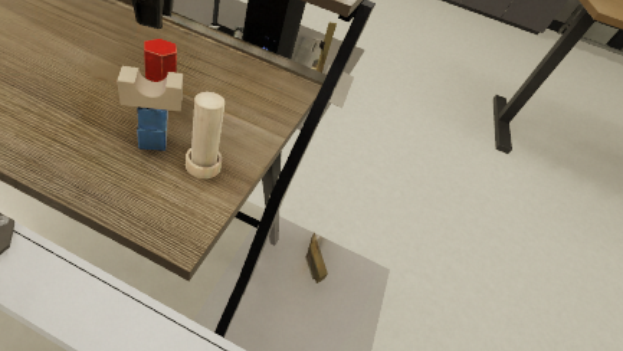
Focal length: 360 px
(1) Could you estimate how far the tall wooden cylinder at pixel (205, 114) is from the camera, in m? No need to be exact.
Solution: 0.34 metres
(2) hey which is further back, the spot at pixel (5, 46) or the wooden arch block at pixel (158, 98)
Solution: the spot at pixel (5, 46)
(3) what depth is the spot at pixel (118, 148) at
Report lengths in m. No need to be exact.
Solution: 0.39 metres
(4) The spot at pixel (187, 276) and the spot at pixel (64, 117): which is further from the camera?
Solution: the spot at pixel (64, 117)
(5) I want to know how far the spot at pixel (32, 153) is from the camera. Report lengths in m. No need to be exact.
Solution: 0.34 metres
